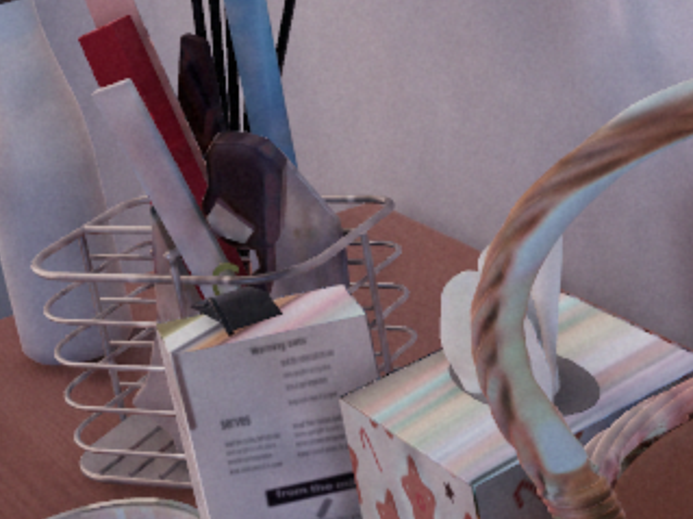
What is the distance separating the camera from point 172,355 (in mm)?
777

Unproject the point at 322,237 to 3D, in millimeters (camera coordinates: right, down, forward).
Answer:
(-11, -10, 944)

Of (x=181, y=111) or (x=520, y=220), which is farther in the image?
(x=181, y=111)

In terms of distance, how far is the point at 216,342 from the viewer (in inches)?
30.77

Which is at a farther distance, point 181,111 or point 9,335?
point 9,335

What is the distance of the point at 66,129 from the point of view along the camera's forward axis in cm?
111.3

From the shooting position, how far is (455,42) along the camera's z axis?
117.7 cm

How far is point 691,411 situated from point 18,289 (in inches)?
20.60

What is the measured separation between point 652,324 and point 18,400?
1.075 feet

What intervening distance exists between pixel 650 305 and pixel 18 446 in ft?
1.05

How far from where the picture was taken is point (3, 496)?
1000 millimetres

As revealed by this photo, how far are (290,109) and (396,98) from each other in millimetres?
181

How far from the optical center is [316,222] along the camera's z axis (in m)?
0.94

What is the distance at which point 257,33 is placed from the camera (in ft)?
3.09

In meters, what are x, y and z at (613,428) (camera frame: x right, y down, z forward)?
(0.085, 0.054, 0.680)

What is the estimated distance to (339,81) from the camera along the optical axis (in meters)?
1.35

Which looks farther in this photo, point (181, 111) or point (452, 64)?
point (452, 64)

